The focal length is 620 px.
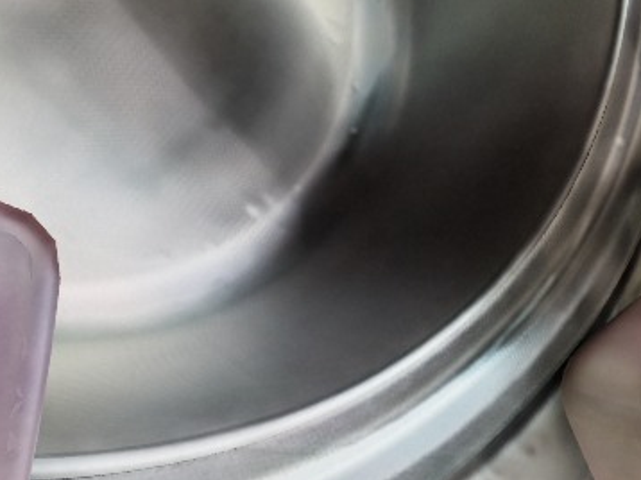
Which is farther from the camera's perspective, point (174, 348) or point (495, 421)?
point (174, 348)

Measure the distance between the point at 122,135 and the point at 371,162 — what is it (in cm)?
12.6

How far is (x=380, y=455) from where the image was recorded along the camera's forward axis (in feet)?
0.577

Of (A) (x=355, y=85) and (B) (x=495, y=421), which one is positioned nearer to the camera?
(B) (x=495, y=421)

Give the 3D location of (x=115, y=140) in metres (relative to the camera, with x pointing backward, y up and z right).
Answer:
(-0.298, 0.046, -0.095)

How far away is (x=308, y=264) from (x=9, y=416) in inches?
7.72

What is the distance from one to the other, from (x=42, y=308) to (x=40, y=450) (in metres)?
0.055

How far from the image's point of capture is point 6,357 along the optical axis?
0.112 meters

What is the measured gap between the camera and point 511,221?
227 mm

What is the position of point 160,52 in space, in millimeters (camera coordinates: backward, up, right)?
(-308, 89, -76)

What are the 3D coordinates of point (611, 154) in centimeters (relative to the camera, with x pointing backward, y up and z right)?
(-22.8, 3.2, 11.1)

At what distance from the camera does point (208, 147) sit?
31.5cm

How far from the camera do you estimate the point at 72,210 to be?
285 millimetres

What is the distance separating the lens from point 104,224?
291 mm

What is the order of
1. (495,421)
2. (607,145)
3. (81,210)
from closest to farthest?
(495,421) < (607,145) < (81,210)

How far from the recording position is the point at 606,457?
0.670 ft

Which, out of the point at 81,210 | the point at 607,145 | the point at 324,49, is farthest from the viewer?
the point at 324,49

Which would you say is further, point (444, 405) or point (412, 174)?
point (412, 174)

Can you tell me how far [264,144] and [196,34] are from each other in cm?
6.2

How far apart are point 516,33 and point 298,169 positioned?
128mm

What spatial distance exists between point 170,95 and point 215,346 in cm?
13.4

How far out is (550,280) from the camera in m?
0.211

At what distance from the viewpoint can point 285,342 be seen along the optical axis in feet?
0.750
